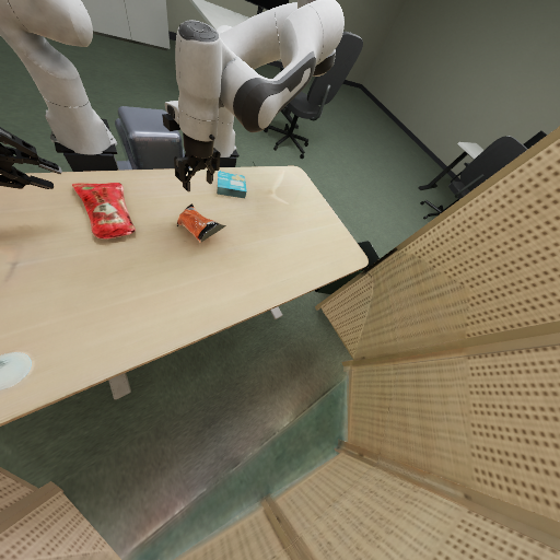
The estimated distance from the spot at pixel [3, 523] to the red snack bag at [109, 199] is 39.9 in.
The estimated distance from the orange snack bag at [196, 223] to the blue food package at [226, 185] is 10.9 in.
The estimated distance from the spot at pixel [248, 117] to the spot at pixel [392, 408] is 51.2 in.
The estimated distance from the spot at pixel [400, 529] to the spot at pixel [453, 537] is 5.4 in.
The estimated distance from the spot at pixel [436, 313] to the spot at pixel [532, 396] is 13.6 in.
